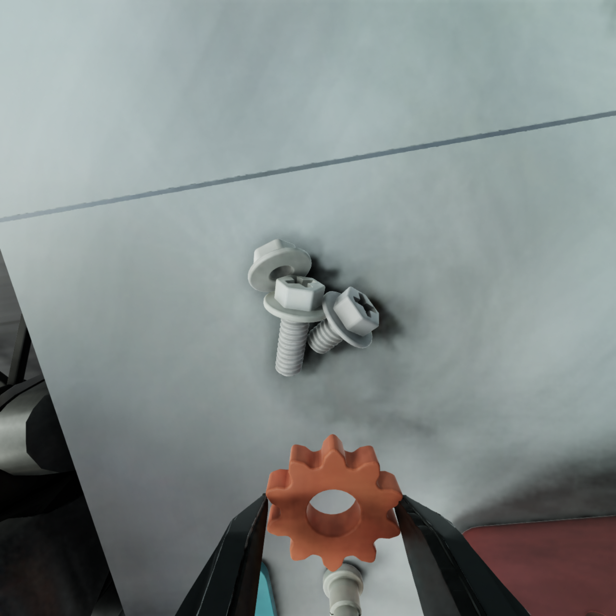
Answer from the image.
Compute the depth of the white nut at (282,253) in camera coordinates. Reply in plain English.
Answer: It's roughly 10.0 cm from the lens.
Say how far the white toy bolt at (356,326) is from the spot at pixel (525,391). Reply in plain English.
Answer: I get 12.2 cm.
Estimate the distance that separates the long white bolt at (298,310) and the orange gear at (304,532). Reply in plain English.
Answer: It's about 8.9 cm.
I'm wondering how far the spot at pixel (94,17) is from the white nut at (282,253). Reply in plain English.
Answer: roughly 15.4 cm
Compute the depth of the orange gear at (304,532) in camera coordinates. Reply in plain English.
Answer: Estimated at 9.0 cm.
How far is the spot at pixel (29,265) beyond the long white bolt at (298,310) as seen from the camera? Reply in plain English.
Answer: That's about 2.8 cm.
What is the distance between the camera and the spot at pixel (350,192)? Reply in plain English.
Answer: 12.3 cm.
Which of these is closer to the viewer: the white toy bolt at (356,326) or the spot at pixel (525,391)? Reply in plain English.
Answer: Looks like the white toy bolt at (356,326).
